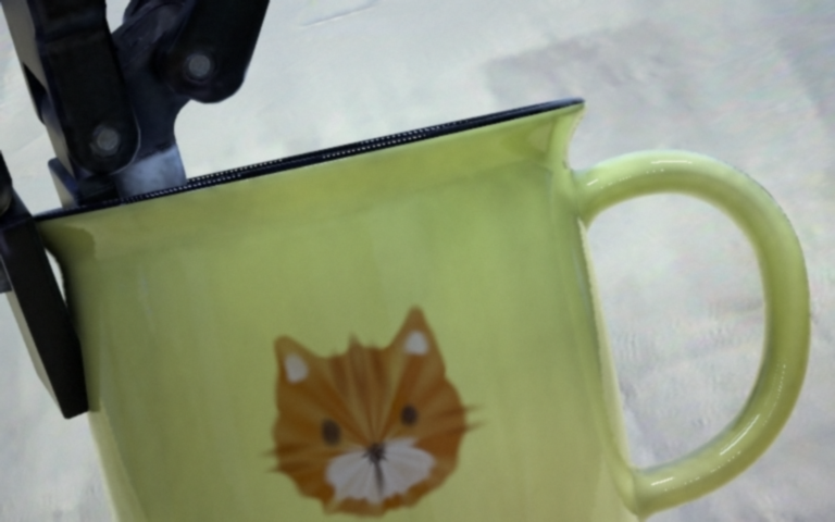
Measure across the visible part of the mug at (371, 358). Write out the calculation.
Physical span ≈ 12.1 cm
Edges: (88, 418), (805, 267)
Span in pixels = √((805 − 88)² + (418 − 267)²) = 733 px
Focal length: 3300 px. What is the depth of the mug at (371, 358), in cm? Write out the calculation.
Distance = focal length × physical span / span in pixels = 3300 × 12.1 / 733 = 54.5 cm
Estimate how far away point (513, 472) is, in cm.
51.4
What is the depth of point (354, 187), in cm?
50.4
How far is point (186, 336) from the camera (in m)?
0.512
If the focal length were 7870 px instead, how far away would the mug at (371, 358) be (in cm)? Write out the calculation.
Distance = focal length × physical span / span in pixels = 7870 × 12.1 / 733 = 129.9 cm
